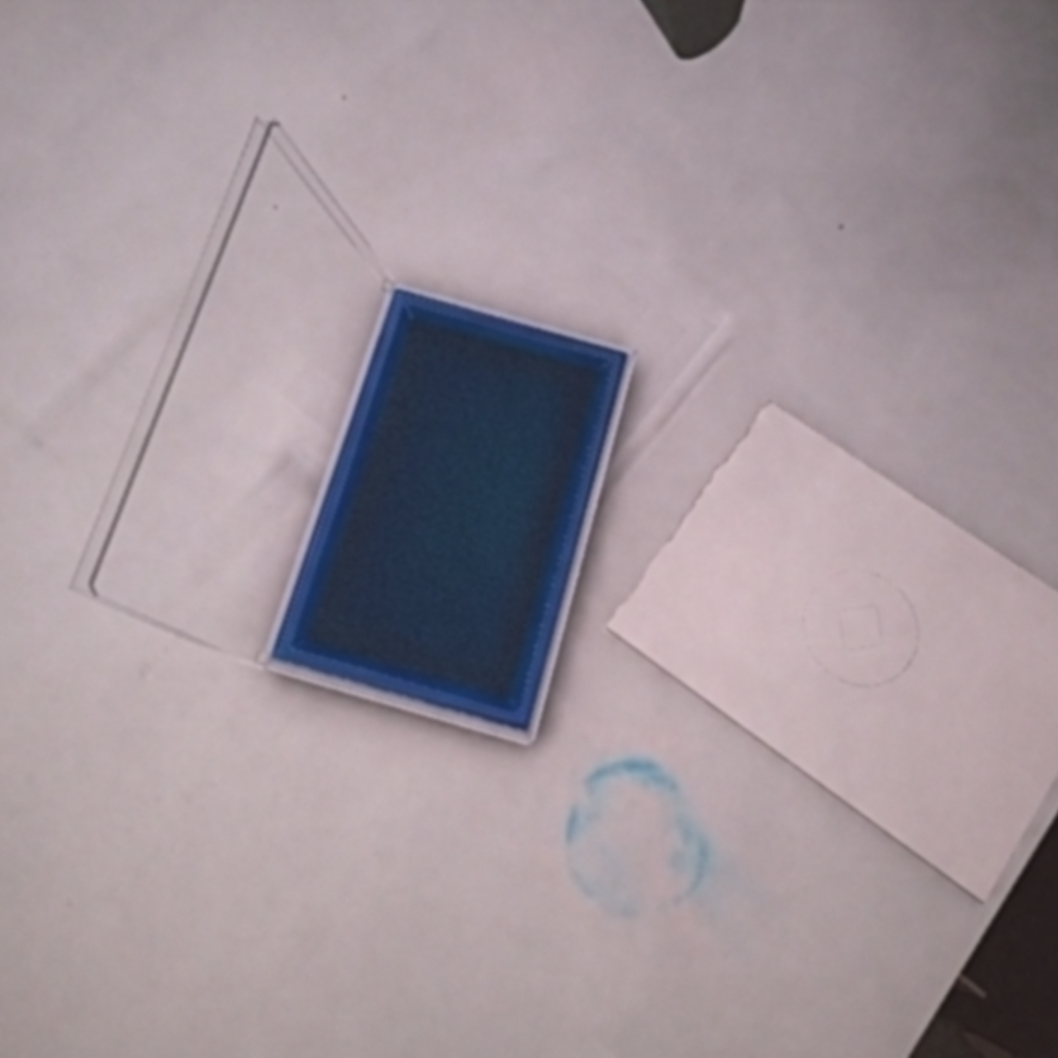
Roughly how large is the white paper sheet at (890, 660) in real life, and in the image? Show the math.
Actual size ≈ 14.6 cm
Endpoints: (682, 521), (1057, 772)
Size in the image = √((1057 − 682)² + (772 − 521)²) = 451 px
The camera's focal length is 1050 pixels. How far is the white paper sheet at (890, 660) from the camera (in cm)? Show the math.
Depth = focal length × actual size / size in the image = 1050 × 14.6 / 451 = 34.0 cm
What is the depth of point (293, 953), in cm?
31.9
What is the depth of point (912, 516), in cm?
36.3
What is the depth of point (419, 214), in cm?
38.6
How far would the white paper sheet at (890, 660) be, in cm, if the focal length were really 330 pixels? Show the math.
Depth = focal length × actual size / size in the image = 330 × 14.6 / 451 = 10.7 cm
